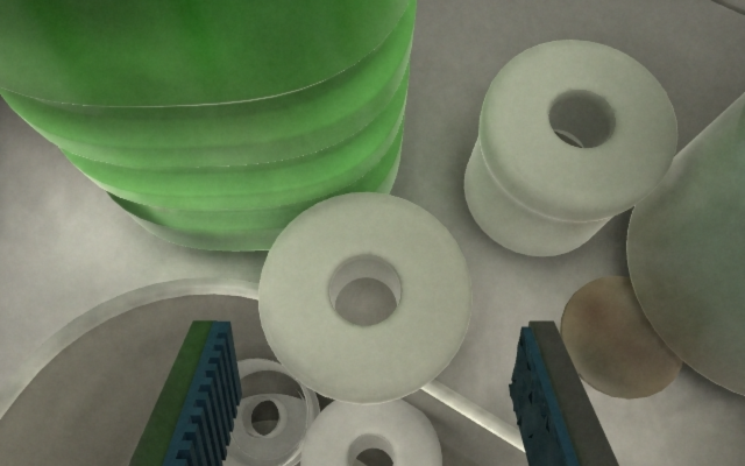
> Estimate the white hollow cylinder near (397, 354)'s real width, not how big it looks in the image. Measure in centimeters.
5.6 cm
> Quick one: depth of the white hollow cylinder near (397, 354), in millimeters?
148 mm
